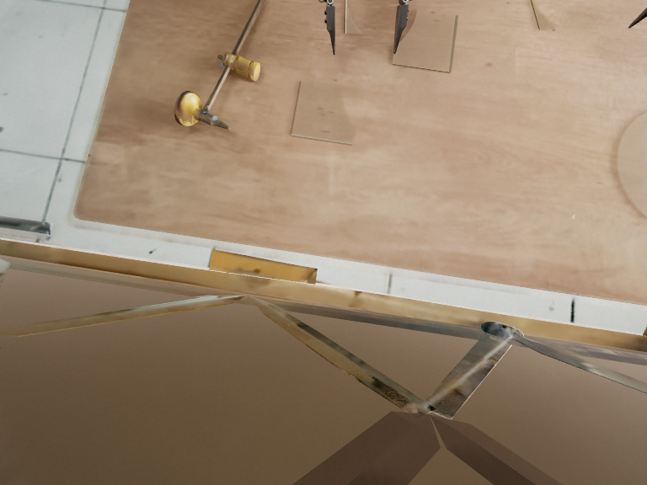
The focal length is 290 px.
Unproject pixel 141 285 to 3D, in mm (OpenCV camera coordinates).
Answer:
(-212, 51, 339)

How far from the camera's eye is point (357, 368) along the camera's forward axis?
23.6 centimetres

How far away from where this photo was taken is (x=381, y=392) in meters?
0.210

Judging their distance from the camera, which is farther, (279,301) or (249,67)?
(249,67)

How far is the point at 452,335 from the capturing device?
32.6 cm

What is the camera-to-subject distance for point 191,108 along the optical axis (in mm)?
468

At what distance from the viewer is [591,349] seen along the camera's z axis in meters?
0.341

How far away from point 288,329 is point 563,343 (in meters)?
0.330

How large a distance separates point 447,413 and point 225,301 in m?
0.240

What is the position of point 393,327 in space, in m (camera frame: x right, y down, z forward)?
(0.079, 0.095, 0.326)

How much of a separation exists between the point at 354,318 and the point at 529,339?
21.1 cm

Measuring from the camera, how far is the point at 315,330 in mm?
290

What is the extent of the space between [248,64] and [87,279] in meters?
0.405

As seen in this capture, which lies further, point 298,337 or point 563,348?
point 563,348

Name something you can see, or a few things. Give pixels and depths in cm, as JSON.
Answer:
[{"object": "clear glass offcut", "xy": [317, 113], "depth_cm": 50.7}, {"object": "small clear glass triangle", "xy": [539, 16], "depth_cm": 52.7}]

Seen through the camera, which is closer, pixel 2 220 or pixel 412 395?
pixel 412 395

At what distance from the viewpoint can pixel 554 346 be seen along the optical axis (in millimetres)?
336

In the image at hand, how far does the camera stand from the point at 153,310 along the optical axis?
0.930 ft
